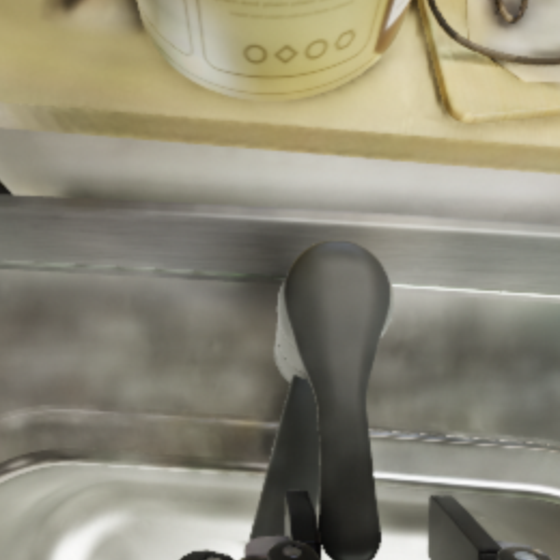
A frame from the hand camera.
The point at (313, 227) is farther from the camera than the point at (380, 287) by 5.6 centimeters.
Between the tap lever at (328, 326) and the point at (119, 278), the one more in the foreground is the tap lever at (328, 326).
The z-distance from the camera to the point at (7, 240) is 26.2 centimeters.
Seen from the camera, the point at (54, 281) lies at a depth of 28.6 centimeters.
